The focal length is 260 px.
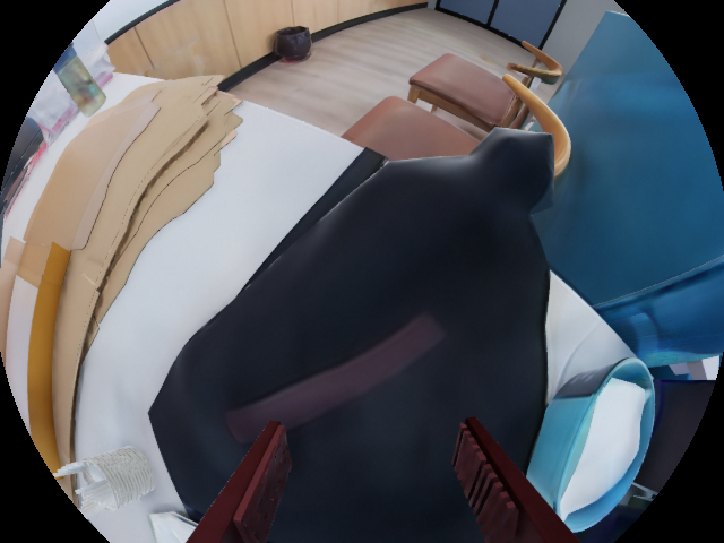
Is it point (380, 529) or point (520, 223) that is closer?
point (380, 529)

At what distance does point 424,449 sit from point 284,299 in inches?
4.73

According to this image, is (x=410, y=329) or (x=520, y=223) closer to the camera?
(x=410, y=329)

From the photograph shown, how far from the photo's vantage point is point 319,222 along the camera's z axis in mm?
175

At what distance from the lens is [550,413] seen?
5.35 inches

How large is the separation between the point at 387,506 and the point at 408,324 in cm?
12.4

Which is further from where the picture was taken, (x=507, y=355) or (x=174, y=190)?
(x=174, y=190)

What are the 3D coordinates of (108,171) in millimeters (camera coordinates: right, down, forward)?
(-309, -122, 182)

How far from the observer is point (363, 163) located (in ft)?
0.655

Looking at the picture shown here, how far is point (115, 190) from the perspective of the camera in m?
0.176

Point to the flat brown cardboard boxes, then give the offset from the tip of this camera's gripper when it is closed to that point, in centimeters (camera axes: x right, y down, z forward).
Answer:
[112,209], offset (-26.4, -12.8, 9.4)

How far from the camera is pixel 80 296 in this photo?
140mm

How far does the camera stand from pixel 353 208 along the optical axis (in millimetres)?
146

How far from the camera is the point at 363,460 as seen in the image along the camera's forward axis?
114 mm

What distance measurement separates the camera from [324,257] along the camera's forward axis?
13.8 centimetres

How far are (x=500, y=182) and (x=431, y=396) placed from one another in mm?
153

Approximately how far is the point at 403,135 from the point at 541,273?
66.0 centimetres

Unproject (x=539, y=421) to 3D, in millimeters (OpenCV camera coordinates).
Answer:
(127, 108, 130)
